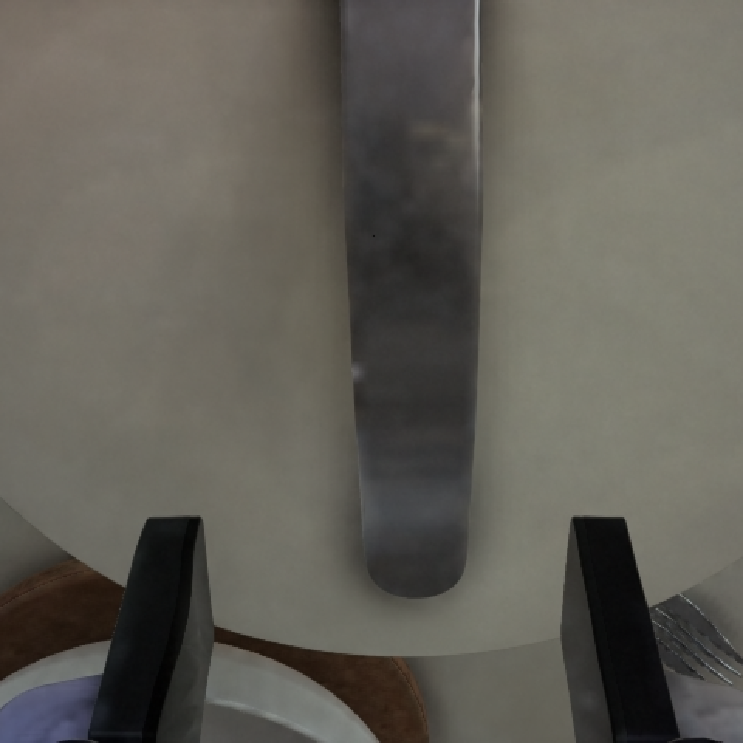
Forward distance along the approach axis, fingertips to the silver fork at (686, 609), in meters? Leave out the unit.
0.199
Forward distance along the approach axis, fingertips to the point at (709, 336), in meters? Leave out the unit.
0.077
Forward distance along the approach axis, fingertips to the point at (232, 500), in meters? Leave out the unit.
0.077
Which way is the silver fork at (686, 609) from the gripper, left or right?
right
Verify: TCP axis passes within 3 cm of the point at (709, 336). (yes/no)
No.
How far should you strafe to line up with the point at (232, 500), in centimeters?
left by 3.3
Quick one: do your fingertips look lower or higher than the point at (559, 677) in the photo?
Higher.
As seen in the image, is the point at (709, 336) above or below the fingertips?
Above.
